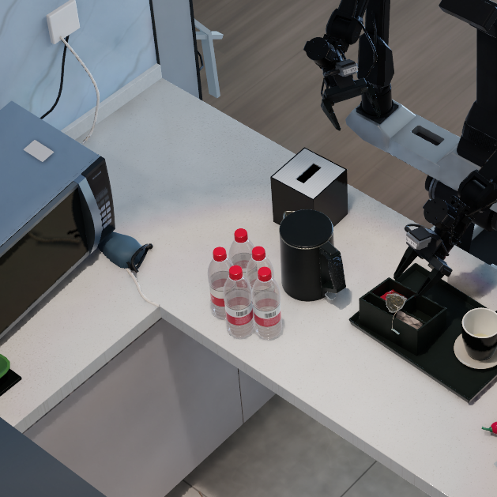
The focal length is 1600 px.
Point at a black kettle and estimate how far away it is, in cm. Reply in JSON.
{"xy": [305, 280], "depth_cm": 364.5}
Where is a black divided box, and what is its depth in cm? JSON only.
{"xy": [408, 338], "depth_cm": 355.3}
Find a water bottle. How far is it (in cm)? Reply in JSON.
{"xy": [265, 298], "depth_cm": 350.9}
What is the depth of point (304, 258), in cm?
359.5
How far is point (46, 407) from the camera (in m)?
3.499
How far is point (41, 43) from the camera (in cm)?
383.5
